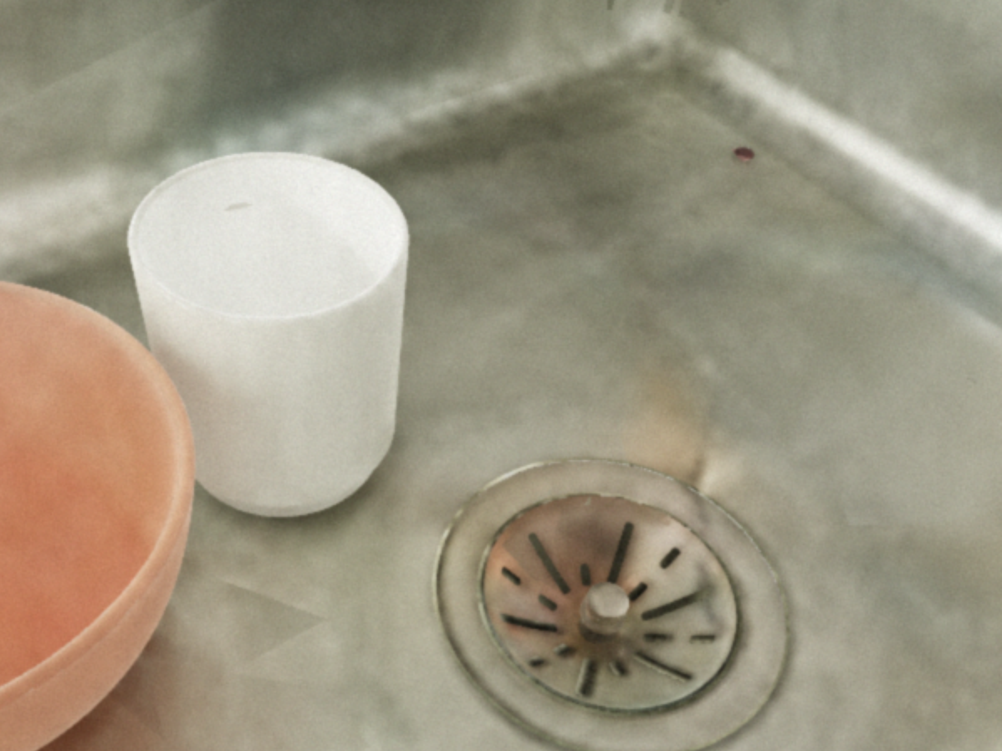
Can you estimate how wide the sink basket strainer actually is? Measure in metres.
0.085

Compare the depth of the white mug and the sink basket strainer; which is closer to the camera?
white mug

